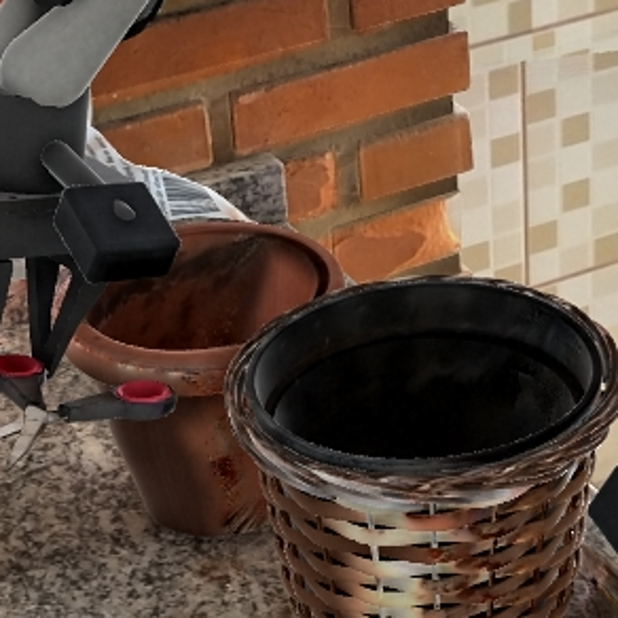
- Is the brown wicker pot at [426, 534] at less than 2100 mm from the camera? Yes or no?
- yes
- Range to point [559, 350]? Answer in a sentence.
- Its depth is about 1099 mm.
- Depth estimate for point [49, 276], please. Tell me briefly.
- About 973 mm.
